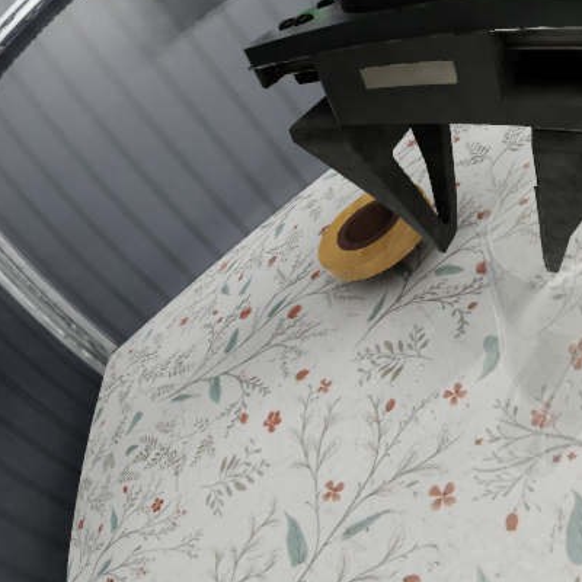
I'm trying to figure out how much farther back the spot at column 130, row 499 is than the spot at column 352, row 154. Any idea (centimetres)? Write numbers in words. Twenty centimetres.
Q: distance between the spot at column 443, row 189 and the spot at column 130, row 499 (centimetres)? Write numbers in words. Thirty-five centimetres.
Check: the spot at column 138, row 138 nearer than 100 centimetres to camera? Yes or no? Yes.
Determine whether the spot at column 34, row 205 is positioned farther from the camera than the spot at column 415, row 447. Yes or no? Yes.
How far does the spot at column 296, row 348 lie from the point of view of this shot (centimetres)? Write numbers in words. Thirty-one centimetres.
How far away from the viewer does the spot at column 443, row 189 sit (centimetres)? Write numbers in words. Fourteen centimetres.
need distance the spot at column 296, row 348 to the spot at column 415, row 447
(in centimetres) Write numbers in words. Fourteen centimetres.
